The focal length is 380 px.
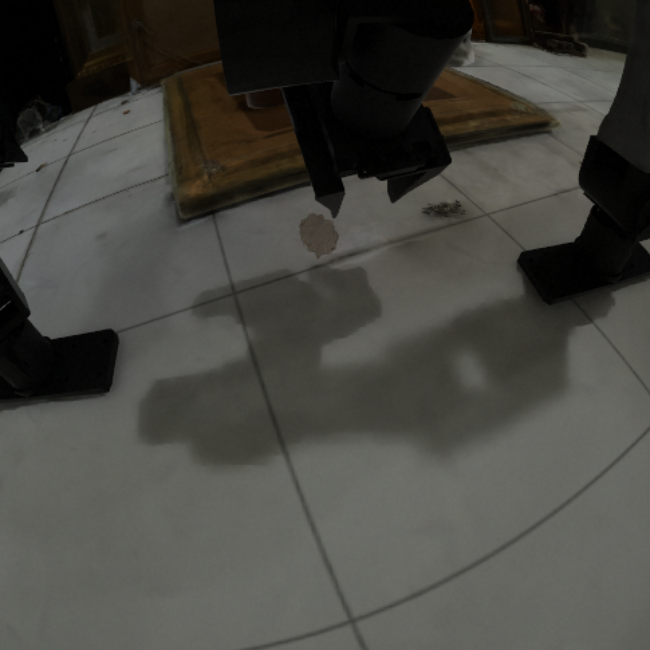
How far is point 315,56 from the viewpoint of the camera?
0.430 feet

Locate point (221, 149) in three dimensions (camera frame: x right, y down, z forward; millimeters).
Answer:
(-154, -259, 508)

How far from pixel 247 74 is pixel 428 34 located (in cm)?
8.0

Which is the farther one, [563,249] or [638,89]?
[563,249]

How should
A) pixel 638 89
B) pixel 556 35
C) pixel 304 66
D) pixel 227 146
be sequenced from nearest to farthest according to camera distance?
pixel 304 66 < pixel 638 89 < pixel 227 146 < pixel 556 35

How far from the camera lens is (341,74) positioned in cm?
18.3

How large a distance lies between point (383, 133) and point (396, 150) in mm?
19

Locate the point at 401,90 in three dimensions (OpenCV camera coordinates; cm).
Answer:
(4.1, -12.0, 16.7)

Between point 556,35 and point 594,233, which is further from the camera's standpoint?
point 556,35

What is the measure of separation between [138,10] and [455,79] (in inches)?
38.08

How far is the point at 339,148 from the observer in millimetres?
223

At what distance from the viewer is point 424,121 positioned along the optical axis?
9.04 inches

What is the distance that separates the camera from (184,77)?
0.86 metres

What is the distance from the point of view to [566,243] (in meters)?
0.37

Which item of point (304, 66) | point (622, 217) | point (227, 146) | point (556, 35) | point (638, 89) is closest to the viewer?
point (304, 66)

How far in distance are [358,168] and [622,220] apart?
9.61 inches

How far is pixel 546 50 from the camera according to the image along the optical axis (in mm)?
1122

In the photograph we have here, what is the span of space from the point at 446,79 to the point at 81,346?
0.83 meters

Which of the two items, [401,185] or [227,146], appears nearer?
[401,185]

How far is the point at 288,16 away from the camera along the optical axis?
114mm

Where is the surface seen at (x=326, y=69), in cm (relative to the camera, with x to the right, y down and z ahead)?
(0.1, -11.0, 13.8)

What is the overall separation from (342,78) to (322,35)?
0.07 m

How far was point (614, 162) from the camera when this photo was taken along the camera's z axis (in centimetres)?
24.8
